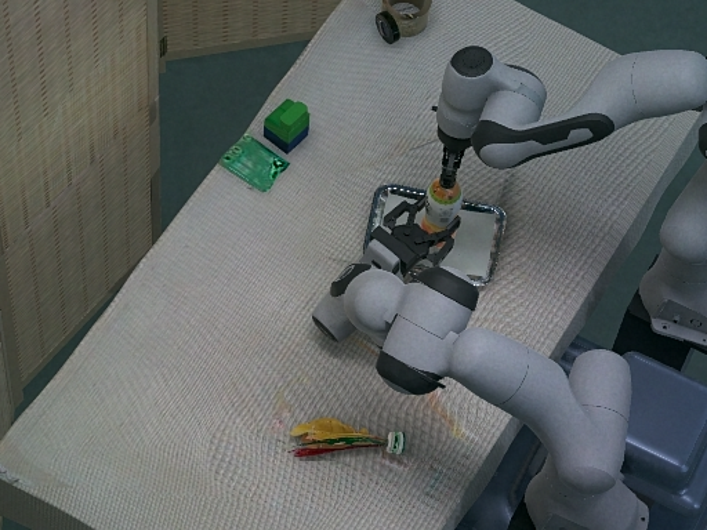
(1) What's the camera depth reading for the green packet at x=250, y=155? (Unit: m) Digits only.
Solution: 4.17
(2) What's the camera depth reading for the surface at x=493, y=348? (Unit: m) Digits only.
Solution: 3.40
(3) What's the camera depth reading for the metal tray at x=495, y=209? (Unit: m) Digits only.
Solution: 4.14
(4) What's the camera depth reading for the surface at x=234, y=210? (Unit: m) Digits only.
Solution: 4.12
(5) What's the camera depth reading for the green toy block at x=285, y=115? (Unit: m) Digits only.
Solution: 4.12
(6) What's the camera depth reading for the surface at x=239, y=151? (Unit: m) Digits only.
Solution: 4.18
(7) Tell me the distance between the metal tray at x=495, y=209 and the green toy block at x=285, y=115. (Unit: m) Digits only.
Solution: 0.44
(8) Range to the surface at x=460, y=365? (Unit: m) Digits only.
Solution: 3.40
